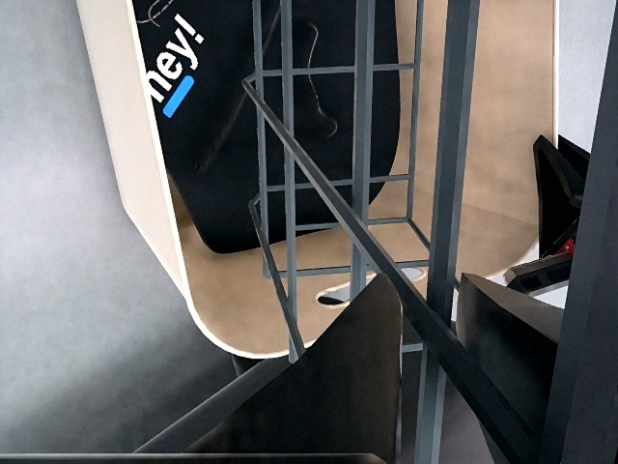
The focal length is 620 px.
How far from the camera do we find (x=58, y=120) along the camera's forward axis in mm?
467

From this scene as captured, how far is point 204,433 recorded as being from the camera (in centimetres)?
45.5

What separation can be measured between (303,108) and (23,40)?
0.669ft

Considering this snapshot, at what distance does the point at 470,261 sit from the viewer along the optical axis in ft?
1.376

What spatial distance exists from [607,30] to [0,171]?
3.364ft

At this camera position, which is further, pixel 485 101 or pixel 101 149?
pixel 101 149

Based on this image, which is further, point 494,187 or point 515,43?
point 494,187

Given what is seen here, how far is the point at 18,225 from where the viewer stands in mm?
459

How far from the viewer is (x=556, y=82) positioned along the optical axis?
1.260 ft

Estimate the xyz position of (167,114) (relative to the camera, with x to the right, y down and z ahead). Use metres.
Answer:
(-0.095, -0.079, 0.418)

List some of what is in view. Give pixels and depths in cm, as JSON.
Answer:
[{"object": "wire rack", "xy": [585, 396], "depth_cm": 4.5}]

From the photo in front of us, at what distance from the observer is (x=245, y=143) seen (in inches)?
17.59

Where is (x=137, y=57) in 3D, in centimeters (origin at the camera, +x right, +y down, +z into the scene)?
(-7.3, -7.5, 26.7)

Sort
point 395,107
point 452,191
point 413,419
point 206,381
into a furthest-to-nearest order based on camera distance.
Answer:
point 206,381 > point 395,107 > point 413,419 > point 452,191

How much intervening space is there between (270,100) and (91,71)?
145 millimetres

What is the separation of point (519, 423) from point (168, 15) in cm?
39.2

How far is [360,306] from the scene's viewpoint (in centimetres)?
7.5

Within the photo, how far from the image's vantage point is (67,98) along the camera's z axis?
468 millimetres
